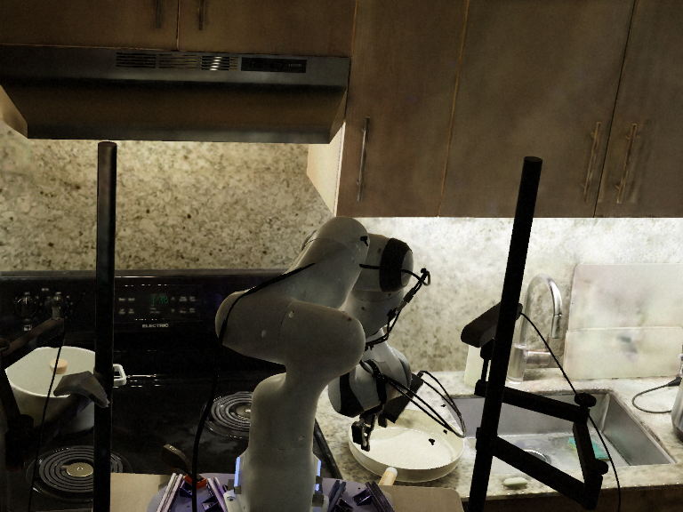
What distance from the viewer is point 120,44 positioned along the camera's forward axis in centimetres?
254.3

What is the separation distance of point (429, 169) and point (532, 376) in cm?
89.5

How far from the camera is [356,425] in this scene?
8.923 ft

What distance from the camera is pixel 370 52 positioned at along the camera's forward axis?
2680mm

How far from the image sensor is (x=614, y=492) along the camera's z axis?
295.6 cm

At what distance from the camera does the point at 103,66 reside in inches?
100.24

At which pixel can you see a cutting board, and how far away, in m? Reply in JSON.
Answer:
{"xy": [661, 298], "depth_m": 3.483}

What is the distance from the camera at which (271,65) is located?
263.1cm

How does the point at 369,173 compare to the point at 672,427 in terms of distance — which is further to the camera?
the point at 672,427

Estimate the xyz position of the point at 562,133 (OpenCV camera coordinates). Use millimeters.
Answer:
(525, -291, 2877)

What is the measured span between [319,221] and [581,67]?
78.0cm

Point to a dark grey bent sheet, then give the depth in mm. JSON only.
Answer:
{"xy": [83, 384], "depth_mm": 1837}

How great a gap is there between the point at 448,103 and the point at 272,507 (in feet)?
3.749

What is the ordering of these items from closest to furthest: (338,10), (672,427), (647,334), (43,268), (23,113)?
(23,113)
(338,10)
(43,268)
(672,427)
(647,334)

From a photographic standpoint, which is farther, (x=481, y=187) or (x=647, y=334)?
(x=647, y=334)

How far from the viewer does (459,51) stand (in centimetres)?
273.1

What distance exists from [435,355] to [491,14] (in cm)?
107.1

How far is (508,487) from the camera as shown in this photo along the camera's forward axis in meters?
2.906

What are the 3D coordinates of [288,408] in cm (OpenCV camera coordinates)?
(-8.8, 25.3, 200.9)
